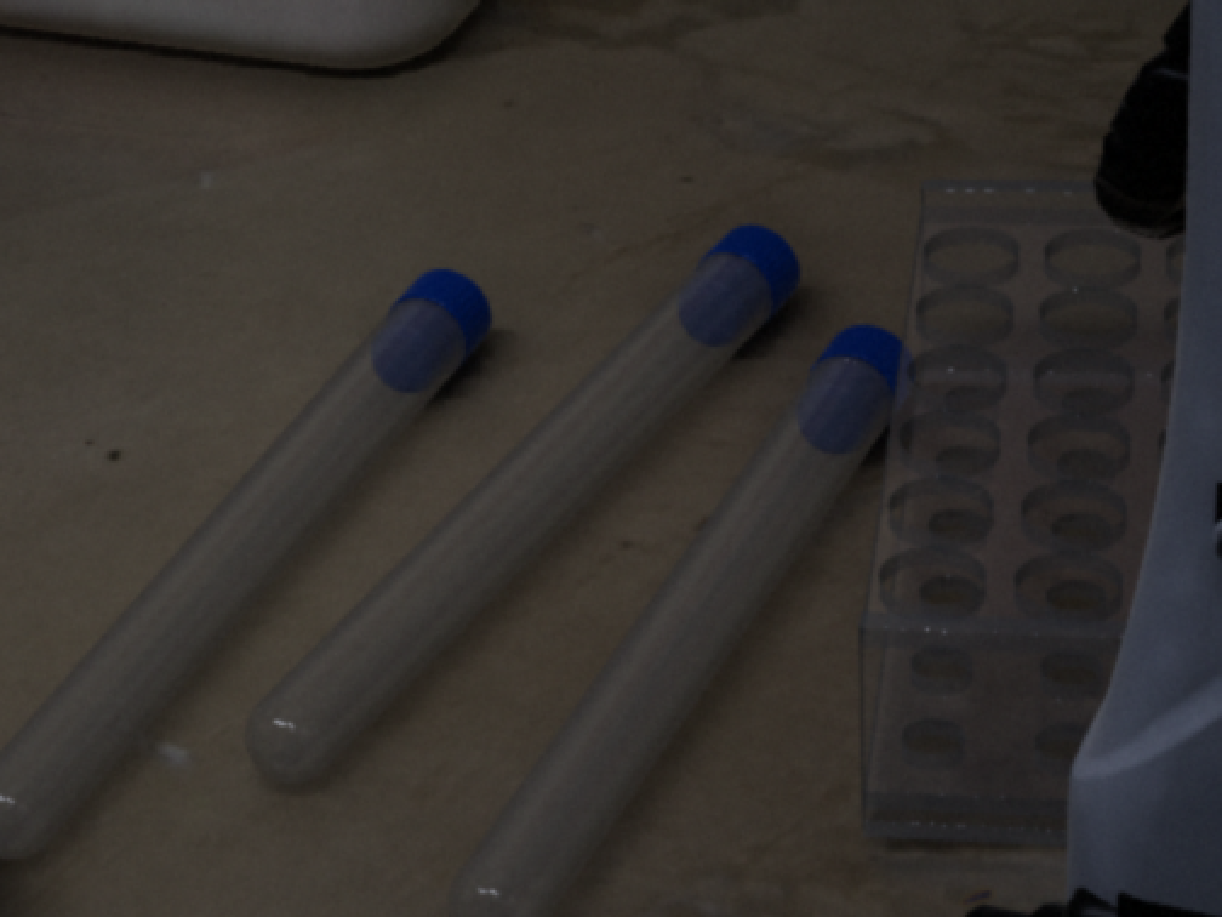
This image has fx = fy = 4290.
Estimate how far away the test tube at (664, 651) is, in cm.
61.9
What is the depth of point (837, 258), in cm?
75.8
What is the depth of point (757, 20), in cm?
84.0
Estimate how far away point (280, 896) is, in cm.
61.6
